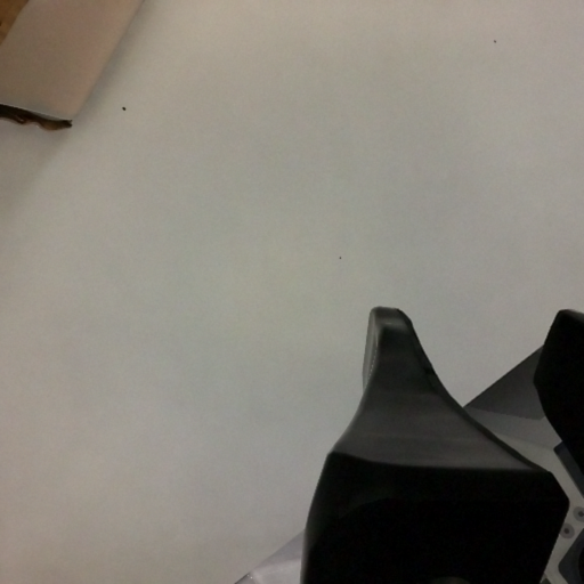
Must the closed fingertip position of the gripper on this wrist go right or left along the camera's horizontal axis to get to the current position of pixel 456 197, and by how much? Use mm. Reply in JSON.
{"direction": "right", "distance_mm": 46}

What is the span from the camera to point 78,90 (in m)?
0.192

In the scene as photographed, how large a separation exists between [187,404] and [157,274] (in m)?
0.072

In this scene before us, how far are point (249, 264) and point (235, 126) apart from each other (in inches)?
2.60

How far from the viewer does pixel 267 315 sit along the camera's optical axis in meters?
0.268

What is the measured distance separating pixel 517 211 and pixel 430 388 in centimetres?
23.6

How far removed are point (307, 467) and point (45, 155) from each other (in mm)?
213

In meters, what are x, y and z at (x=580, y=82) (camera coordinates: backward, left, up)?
(-0.270, -0.151, 0.110)

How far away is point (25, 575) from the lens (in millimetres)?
280

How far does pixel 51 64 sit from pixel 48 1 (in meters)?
0.033

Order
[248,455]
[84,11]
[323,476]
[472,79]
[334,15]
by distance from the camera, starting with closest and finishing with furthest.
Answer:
[323,476] < [84,11] < [334,15] < [472,79] < [248,455]

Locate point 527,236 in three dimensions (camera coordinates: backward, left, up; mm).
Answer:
(-289, -132, 31)

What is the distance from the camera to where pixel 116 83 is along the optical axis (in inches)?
8.79

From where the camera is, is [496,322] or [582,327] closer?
[582,327]

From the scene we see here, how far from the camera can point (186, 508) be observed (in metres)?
0.290

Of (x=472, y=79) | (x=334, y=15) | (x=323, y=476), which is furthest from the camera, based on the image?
(x=472, y=79)

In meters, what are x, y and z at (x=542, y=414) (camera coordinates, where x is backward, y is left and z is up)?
(-0.379, -0.184, -0.090)

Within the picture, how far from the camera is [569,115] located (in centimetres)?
27.4

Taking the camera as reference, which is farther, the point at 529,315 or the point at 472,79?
the point at 529,315

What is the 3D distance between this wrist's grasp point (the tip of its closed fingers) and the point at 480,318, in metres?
0.187

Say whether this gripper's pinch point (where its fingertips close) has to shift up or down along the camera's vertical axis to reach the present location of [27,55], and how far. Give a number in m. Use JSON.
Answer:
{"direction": "up", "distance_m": 0.069}

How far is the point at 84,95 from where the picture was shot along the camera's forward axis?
20.8 cm

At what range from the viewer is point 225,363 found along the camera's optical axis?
27.1 cm

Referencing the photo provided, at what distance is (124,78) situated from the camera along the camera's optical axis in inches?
8.79

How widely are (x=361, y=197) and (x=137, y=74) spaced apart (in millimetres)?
118

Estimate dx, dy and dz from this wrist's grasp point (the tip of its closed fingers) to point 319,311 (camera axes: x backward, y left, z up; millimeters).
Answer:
(-152, 27, 1)

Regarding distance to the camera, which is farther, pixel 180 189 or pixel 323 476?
pixel 180 189
